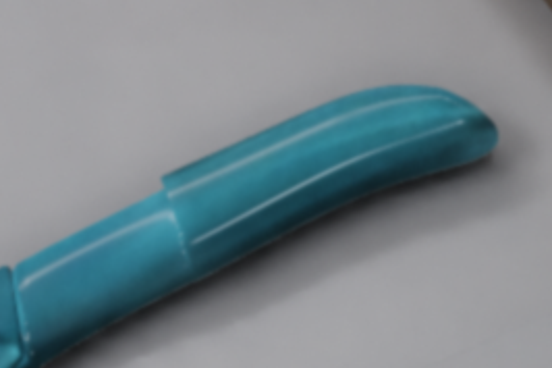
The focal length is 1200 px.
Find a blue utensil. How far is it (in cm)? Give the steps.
Location: (144, 263)
Edges: (18, 318), (460, 97)
Span in pixels = sqrt((460 - 18)^2 + (318 - 97)^2) = 494 px
Real span: about 8.7 cm
Distance from the camera = focal length * real span / span in pixels = 1200 * 8.7 / 494 = 21.1 cm
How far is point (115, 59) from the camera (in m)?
0.26
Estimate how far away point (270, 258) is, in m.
0.22
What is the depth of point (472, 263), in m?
0.21
